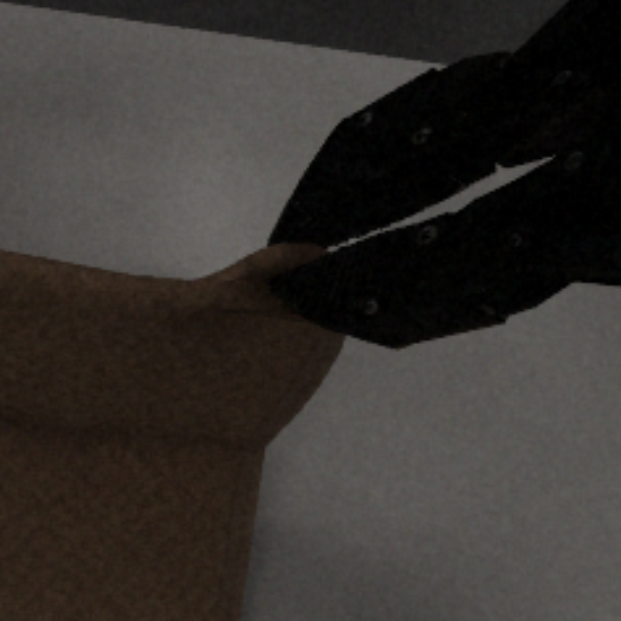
What depth would a depth sensor at the camera report for point x=535, y=37? Give it in cm. Reply in plain English. Point x=535, y=37 has a depth from the camera of 19.2 centimetres.
Point x=525, y=347 from point x=611, y=431, distance? Give it in cm. Reply in plain English. The estimated distance from point x=611, y=431 to point x=525, y=347 is 8.1 centimetres.
Which would the camera see as farther away: point x=575, y=451 or point x=161, y=525? Reply in plain English. In this photo, of point x=575, y=451 and point x=161, y=525, the more distant one is point x=575, y=451.
Quick one: depth of point x=611, y=431? Give it in cm. Reply in plain English. The camera depth at point x=611, y=431 is 51.8 centimetres.
